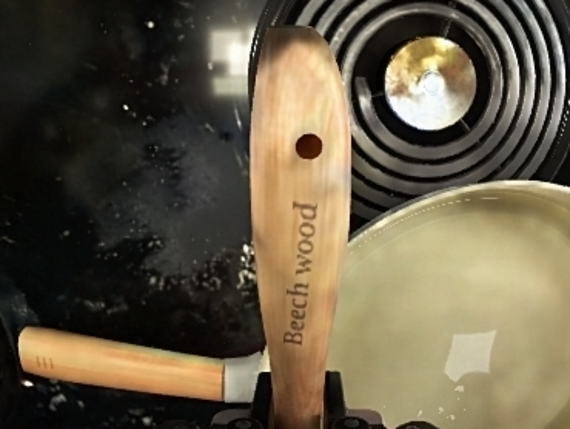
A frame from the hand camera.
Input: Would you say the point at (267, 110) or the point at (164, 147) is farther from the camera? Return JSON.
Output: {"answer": "point at (164, 147)"}
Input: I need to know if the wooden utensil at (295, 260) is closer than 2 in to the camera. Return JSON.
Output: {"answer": false}
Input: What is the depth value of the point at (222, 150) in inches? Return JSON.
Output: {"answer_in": 12.5}
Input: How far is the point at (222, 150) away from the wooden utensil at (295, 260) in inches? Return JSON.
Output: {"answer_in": 8.3}
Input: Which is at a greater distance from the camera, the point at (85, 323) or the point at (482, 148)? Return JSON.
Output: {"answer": "point at (85, 323)"}
